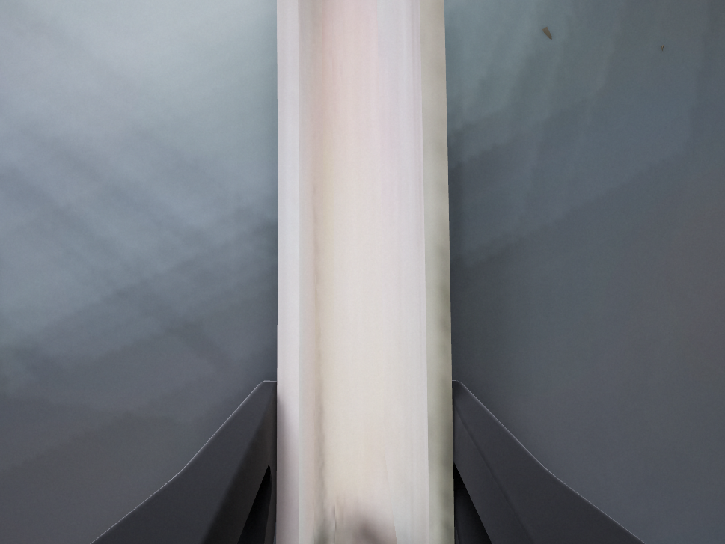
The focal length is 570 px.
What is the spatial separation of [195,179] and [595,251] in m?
0.11

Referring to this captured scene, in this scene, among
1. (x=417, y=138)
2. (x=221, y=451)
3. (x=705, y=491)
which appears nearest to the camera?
(x=221, y=451)

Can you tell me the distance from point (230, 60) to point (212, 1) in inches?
0.67

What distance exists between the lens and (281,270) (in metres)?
0.10

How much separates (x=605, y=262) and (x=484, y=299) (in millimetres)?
34

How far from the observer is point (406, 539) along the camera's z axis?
0.338 ft

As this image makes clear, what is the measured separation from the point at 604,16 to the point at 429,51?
0.09 metres

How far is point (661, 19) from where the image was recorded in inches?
6.14

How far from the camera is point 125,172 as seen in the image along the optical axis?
14.9 cm

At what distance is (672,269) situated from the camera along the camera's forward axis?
15.0 cm

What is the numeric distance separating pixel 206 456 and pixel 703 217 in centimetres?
14.0

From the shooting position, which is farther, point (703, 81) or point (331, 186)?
point (703, 81)

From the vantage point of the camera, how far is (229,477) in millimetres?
70

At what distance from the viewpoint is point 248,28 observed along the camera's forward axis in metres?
0.15

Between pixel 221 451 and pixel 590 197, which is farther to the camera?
pixel 590 197

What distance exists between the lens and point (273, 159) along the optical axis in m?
0.15

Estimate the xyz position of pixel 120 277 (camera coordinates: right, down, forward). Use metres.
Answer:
(-0.062, 0.002, 0.146)

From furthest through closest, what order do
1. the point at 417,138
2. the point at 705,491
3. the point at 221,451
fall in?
the point at 705,491 > the point at 417,138 > the point at 221,451

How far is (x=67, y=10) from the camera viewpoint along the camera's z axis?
152mm

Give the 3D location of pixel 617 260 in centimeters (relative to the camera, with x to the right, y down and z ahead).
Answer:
(6.7, -0.3, 15.0)

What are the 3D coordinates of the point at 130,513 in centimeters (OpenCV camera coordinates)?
(-2.5, 2.6, 6.3)

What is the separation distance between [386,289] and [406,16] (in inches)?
1.96

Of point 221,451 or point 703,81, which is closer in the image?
point 221,451
